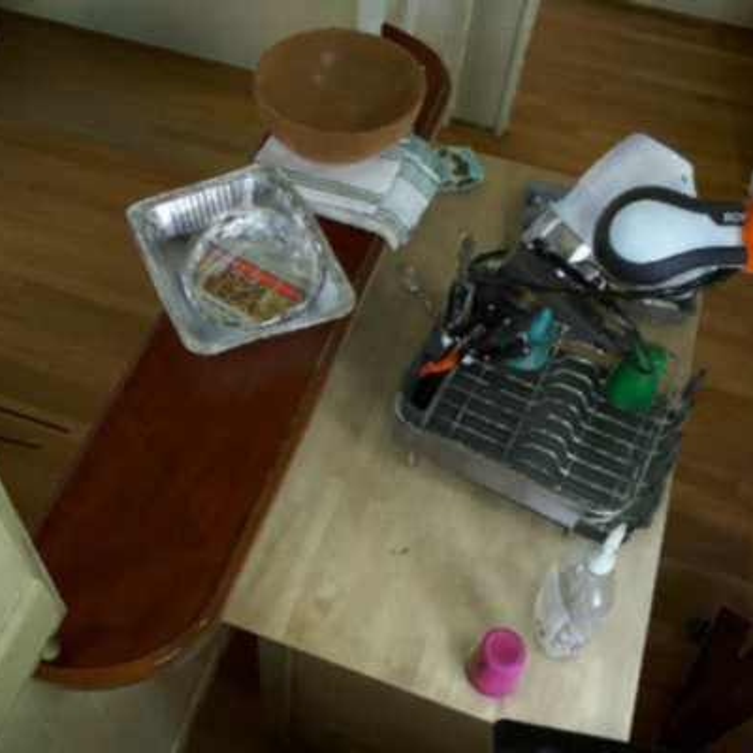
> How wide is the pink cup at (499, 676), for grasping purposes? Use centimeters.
8 centimetres
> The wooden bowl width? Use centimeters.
28 centimetres
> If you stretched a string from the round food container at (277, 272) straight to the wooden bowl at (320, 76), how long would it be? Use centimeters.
43 centimetres
